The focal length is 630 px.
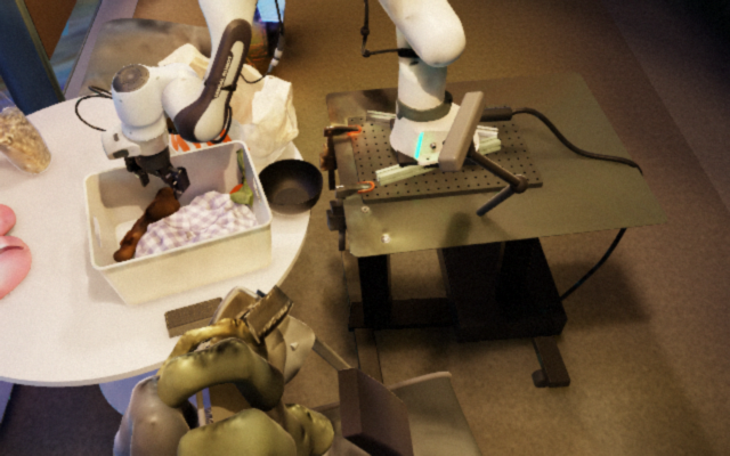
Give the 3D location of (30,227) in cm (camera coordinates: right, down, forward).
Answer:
(-82.7, -0.1, 156.1)

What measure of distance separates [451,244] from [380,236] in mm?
162

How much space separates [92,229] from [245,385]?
2.303 ft

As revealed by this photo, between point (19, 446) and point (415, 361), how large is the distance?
1282 mm

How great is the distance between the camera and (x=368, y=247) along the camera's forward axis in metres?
1.430

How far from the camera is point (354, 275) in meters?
2.291

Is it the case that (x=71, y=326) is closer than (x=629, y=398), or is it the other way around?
(x=71, y=326)

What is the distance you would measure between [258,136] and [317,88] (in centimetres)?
170.1

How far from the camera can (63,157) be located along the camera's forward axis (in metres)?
1.730

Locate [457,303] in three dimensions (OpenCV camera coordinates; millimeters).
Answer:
(306, 250, 2081)

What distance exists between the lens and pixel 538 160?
1.619 meters

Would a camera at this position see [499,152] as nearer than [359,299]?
Yes

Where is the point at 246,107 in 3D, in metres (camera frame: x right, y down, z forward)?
(-0.339, -0.346, 1.816)

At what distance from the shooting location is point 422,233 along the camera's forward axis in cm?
145.9

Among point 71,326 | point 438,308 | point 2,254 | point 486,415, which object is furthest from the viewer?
point 438,308

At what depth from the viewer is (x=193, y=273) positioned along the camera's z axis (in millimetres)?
1399

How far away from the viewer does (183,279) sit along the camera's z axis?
1404mm

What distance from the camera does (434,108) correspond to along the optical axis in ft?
4.792

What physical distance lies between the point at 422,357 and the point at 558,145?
0.900 meters

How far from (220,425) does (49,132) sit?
136.8cm

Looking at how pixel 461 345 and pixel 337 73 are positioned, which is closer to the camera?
pixel 461 345

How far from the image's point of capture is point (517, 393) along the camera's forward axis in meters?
2.094

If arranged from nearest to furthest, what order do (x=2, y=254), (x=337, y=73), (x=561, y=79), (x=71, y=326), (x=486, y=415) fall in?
(x=71, y=326) < (x=2, y=254) < (x=561, y=79) < (x=486, y=415) < (x=337, y=73)
